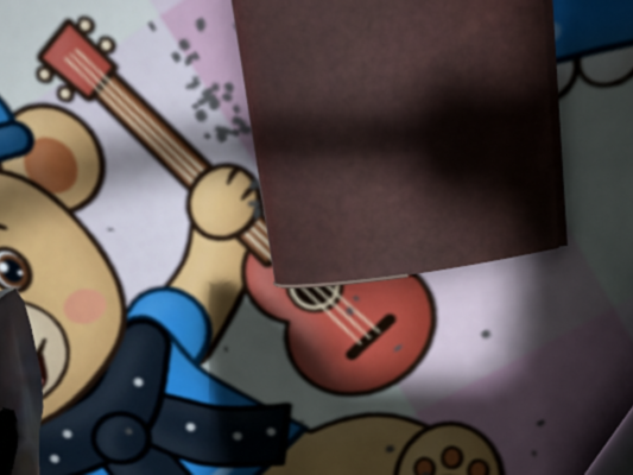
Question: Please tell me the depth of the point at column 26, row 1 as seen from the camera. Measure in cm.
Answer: ~11.8 centimetres.

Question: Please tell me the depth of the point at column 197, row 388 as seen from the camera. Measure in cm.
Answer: ~13.2 centimetres.

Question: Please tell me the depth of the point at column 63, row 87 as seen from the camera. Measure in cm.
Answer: ~12.1 centimetres.

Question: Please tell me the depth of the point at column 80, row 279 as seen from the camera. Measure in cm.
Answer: ~12.9 centimetres.

